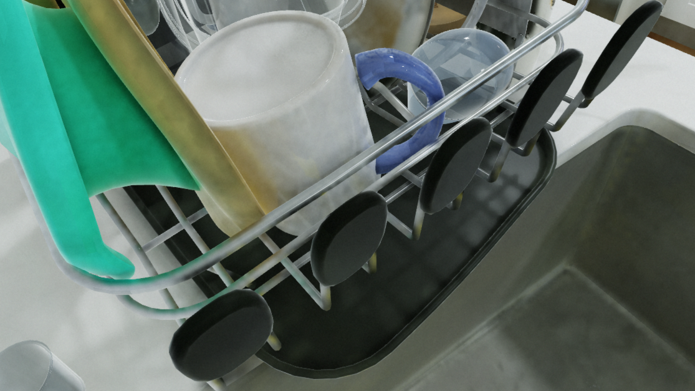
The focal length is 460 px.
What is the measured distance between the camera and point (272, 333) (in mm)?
198

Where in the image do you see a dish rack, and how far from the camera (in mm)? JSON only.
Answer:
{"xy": [247, 318], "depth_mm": 160}

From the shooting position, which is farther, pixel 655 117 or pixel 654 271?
pixel 654 271

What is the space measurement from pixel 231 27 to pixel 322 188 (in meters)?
0.100

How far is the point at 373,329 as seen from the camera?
0.280m

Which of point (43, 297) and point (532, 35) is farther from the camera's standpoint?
point (532, 35)

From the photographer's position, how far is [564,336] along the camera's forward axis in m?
0.501

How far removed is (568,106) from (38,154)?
0.878 ft

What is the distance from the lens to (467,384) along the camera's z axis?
480mm

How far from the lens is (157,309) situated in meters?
0.203

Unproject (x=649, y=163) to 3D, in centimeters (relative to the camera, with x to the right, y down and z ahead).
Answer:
(25.8, -2.8, 40.3)

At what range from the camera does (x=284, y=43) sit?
21.4 cm

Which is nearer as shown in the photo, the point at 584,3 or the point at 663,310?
the point at 584,3

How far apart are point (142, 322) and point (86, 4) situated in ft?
0.739

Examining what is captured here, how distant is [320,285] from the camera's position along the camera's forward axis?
20.9 centimetres

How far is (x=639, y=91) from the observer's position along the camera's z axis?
0.390m

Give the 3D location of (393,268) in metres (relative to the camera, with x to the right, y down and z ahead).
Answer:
(0.030, 0.048, 0.304)

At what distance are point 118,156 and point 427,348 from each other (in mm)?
370
